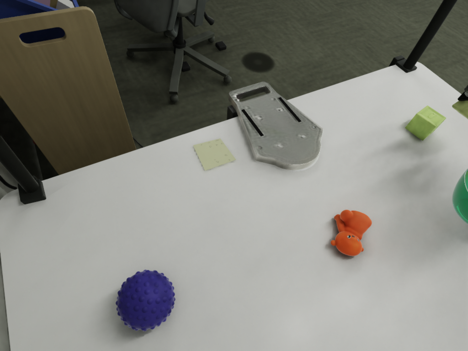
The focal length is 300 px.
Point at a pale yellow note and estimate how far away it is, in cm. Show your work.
Pixel: (207, 154)
Opposite edges: (198, 158), (227, 147)
Apparent size = sqrt((227 - 198)^2 + (158 - 147)^2) = 31 px
Physical size ≈ 7.3 cm
Distance = focal length * physical size / apparent size = 300 * 7.3 / 31 = 70.6 cm
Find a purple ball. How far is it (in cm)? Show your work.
Pixel: (140, 298)
Opposite edges: (130, 277), (160, 323)
Apparent size = sqrt((160 - 130)^2 + (323 - 277)^2) = 55 px
Physical size ≈ 8.2 cm
Distance = focal length * physical size / apparent size = 300 * 8.2 / 55 = 44.7 cm
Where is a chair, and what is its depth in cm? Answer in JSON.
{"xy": [170, 24], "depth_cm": 155.9}
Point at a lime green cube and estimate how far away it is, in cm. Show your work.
Pixel: (421, 128)
Opposite edges: (415, 113), (434, 130)
Apparent size = sqrt((434 - 415)^2 + (130 - 113)^2) = 25 px
Physical size ≈ 6.3 cm
Distance = focal length * physical size / apparent size = 300 * 6.3 / 25 = 75.6 cm
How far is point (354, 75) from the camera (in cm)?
210.6
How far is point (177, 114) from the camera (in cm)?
175.6
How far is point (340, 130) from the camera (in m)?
0.758
